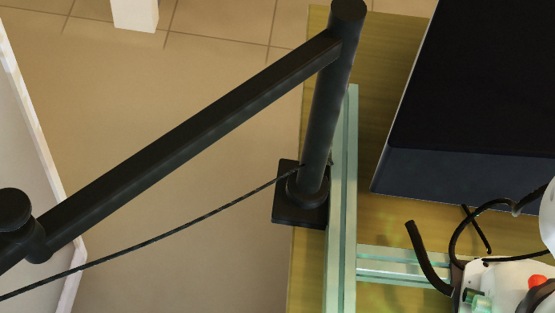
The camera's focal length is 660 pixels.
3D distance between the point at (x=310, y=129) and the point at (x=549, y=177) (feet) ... 1.1
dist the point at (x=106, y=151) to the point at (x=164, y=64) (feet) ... 1.2
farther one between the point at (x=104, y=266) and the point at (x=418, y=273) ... point at (x=104, y=266)
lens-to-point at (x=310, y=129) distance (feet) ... 2.6
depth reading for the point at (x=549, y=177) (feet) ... 2.9
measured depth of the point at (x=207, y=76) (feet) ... 6.8
